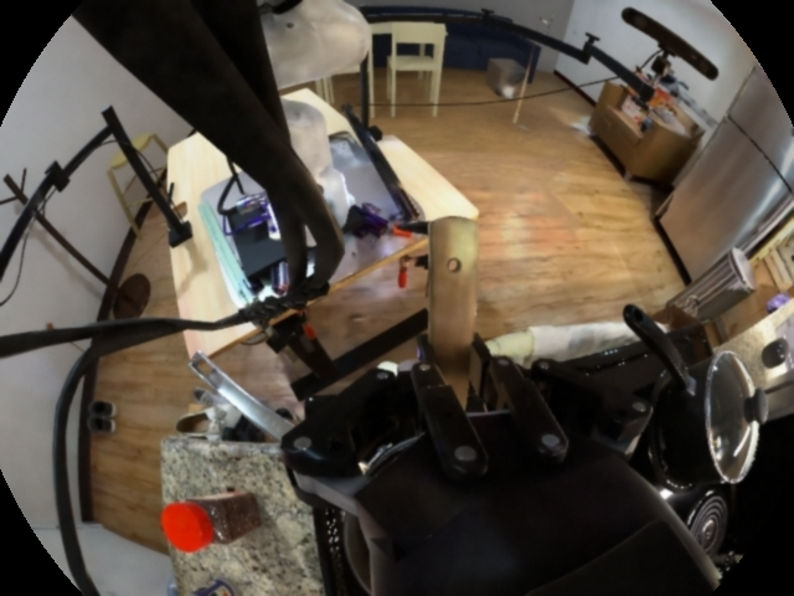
is the black saucepan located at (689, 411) on the gripper's right side
Reply YES or NO.
=> YES.
Is the gripper going to be short of the black saucepan even after moving 0.6 inches in the direction it points? Reply YES or NO.
=> YES.
